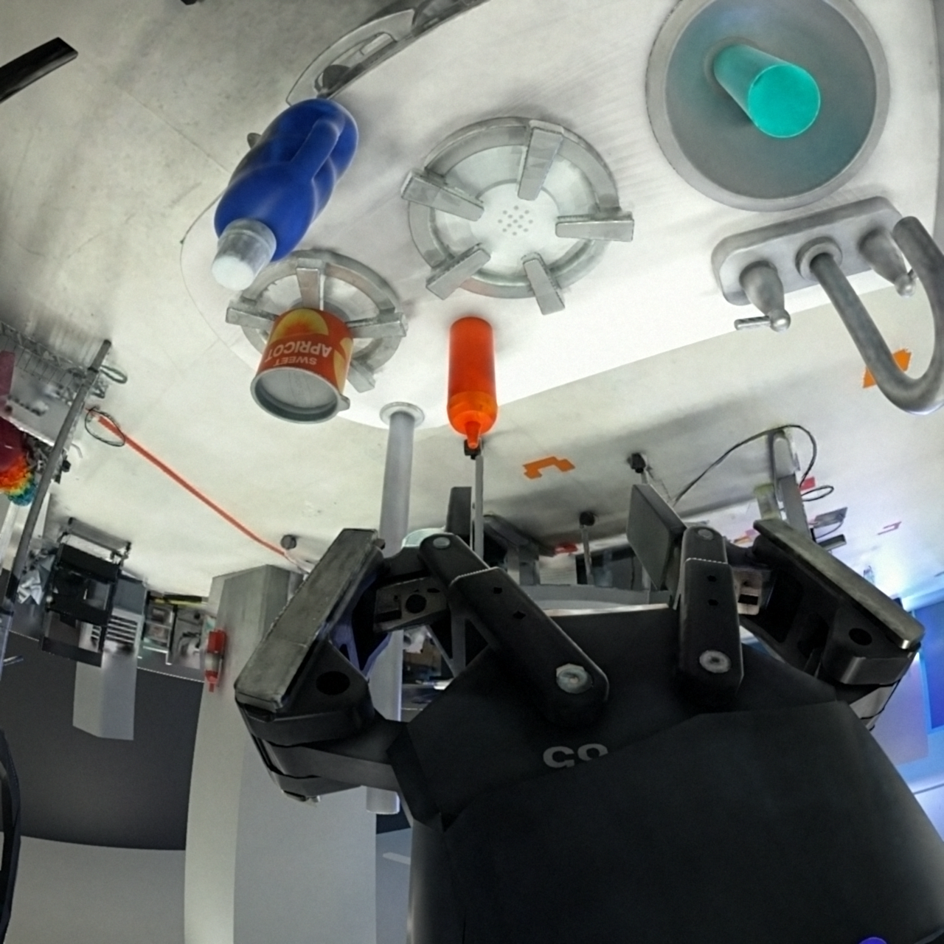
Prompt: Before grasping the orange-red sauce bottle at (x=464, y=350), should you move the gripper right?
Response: no

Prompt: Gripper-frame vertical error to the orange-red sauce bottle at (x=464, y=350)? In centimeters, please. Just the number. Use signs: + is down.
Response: -3

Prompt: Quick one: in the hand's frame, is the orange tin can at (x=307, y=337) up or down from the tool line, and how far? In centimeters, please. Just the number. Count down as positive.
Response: -5

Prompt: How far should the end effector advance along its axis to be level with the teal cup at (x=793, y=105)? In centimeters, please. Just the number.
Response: 10

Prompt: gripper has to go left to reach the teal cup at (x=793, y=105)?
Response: no

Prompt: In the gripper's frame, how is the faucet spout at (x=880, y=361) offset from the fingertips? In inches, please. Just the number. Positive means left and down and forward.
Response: -8, -2, 2

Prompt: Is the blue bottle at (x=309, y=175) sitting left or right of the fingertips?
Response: left

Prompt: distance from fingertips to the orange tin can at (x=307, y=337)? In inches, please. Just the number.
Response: 8

